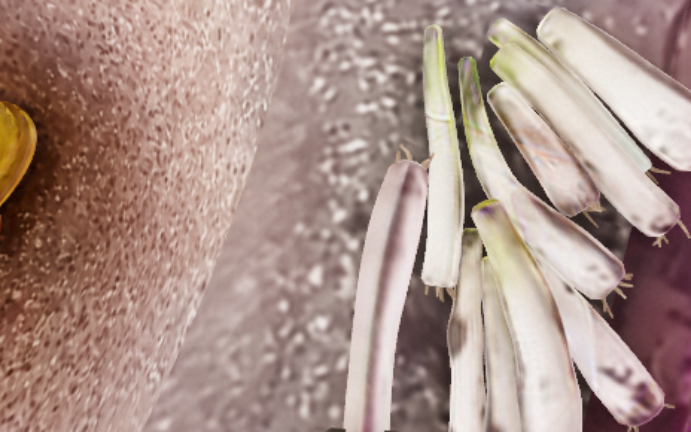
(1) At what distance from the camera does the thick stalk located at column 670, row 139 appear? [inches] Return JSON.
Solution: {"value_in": 6.2}
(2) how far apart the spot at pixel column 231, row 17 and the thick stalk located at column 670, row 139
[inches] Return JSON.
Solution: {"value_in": 7.3}
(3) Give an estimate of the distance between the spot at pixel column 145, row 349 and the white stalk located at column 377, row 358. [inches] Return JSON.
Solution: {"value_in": 7.9}
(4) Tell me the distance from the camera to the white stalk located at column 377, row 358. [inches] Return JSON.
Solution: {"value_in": 4.3}
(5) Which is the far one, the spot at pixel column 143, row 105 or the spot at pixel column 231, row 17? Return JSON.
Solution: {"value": "spot at pixel column 143, row 105"}
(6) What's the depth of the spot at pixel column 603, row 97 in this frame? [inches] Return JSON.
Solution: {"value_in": 6.7}
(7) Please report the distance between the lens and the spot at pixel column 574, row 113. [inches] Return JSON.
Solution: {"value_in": 6.4}
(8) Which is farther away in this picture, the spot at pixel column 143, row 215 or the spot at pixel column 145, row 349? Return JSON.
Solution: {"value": "spot at pixel column 143, row 215"}
